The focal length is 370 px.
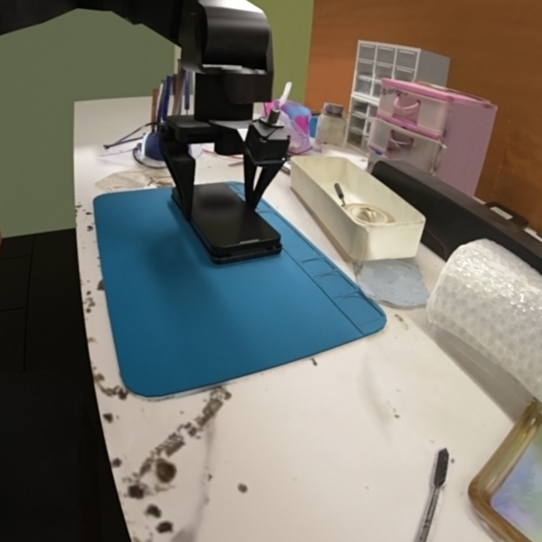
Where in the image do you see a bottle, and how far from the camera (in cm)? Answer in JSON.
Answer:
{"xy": [332, 122], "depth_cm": 66.9}

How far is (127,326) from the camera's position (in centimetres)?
24.4

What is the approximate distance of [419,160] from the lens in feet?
1.518

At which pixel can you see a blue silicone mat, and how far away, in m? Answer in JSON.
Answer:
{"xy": [198, 307], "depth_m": 0.272}

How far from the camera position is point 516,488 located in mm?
163

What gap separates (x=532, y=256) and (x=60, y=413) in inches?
33.32

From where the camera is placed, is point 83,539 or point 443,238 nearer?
point 443,238

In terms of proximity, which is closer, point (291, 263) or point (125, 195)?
point (291, 263)

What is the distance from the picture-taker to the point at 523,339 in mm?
219

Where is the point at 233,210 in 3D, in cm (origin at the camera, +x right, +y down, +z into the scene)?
(-3.8, -6.2, 37.6)

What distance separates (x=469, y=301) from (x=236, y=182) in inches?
13.39

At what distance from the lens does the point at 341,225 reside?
36.7cm

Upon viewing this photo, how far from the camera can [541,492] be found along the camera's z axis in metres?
0.158

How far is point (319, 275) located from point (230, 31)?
0.224 metres

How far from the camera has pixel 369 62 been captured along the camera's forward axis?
24.20 inches

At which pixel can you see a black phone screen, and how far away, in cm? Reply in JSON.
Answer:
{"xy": [223, 225], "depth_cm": 34.5}

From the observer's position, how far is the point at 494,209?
1.659ft

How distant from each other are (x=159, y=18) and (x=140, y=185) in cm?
21.5

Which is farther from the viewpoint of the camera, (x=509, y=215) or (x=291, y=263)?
(x=509, y=215)

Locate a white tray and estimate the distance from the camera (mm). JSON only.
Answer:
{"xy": [318, 171], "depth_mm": 512}

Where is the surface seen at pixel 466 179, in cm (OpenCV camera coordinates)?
(30.5, -13.0, 50.4)
